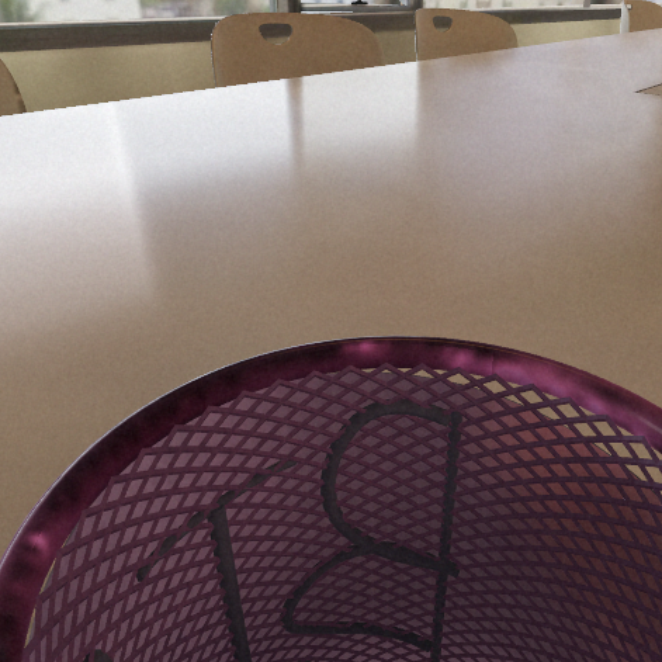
1. Tell which is farther away: the purple mesh bin near (x=222, y=626) or the spot at pixel (x=141, y=442).
The purple mesh bin near (x=222, y=626).
2. From the camera's point of view, which is nearer: the spot at pixel (x=439, y=571) or the spot at pixel (x=246, y=30)?
The spot at pixel (x=439, y=571).
3. Estimate the camera's range to the spot at pixel (x=226, y=637).
~11.9 cm.
4. does the spot at pixel (x=512, y=371) sit closer to the lens than the spot at pixel (x=523, y=619) does
Yes.
5. Tell me the distance from the camera to the spot at pixel (x=169, y=509).
~9.9 cm.
